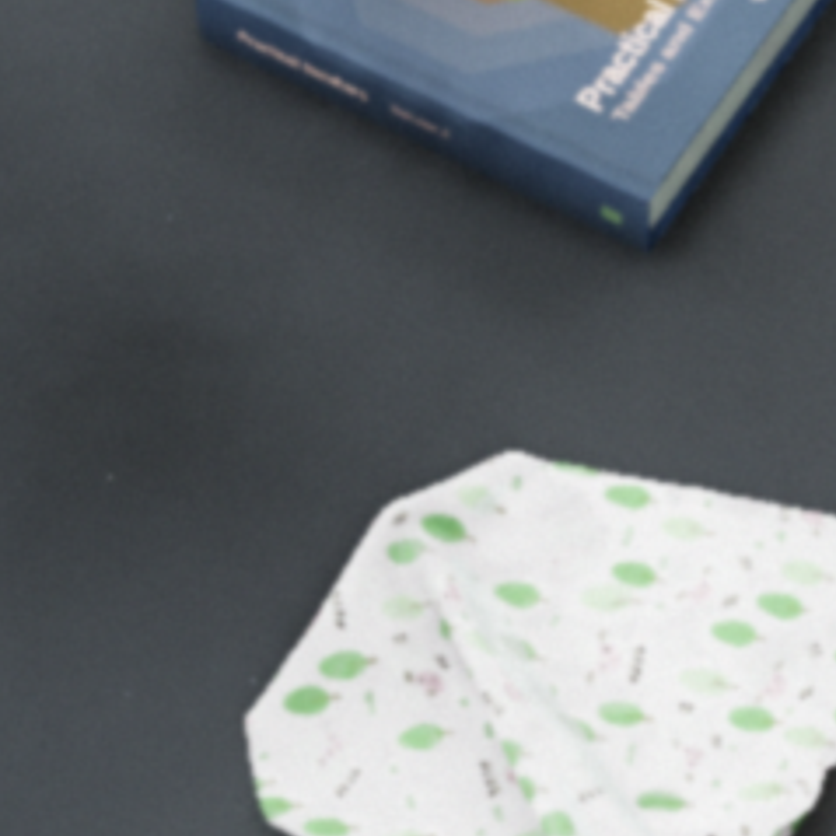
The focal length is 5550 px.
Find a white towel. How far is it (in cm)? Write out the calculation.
Location: (648, 680)
Edges: (367, 534), (800, 820)
Size in pixels = √((800 - 367)² + (820 - 534)²) = 519 px
Physical size ≈ 22.7 cm
Depth = focal length · physical size / size in pixels = 5550 · 22.7 / 519 = 242.7 cm
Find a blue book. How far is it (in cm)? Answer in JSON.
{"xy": [508, 19], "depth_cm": 248.4}
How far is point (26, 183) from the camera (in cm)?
247.8
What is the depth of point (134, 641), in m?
2.349
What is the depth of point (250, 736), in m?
2.321
